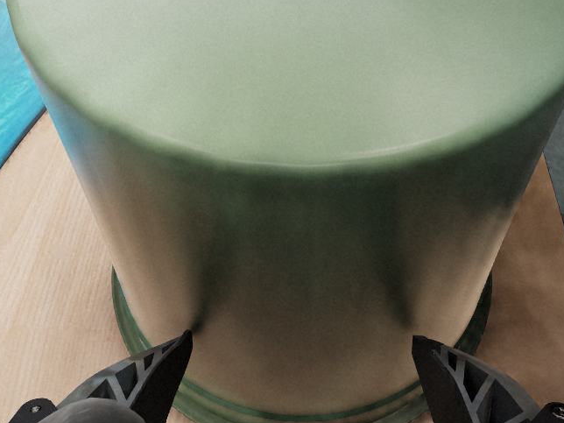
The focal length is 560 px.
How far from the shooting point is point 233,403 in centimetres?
25.1

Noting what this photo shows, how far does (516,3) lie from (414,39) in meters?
0.031

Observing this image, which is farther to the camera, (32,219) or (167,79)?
(32,219)

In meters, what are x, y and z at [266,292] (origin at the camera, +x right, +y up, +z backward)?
(-0.004, -0.024, -0.161)

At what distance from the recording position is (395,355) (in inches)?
8.34

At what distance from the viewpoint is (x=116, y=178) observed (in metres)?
0.142

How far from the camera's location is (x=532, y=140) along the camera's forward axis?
0.138m

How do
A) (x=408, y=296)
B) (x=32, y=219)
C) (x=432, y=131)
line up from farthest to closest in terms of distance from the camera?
(x=32, y=219) → (x=408, y=296) → (x=432, y=131)

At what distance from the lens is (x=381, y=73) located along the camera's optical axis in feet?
0.421

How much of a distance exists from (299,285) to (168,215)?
0.041 metres

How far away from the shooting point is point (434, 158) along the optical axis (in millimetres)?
119

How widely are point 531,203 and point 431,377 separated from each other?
0.220 m

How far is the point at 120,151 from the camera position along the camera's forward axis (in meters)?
0.130

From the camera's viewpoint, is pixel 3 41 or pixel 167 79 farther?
pixel 3 41

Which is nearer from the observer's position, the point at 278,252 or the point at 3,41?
the point at 278,252

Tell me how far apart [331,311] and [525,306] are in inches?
7.70

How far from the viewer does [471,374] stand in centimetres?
17.1

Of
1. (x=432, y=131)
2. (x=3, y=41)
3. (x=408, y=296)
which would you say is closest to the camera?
(x=432, y=131)

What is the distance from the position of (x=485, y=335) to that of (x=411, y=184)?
0.715ft

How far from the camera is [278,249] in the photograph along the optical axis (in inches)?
5.55

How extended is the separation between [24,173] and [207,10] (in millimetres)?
282

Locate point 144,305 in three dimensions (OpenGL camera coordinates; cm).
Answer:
(-5.3, -3.7, -21.9)

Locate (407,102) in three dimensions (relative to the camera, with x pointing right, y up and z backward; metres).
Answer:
(0.028, 0.024, -0.123)
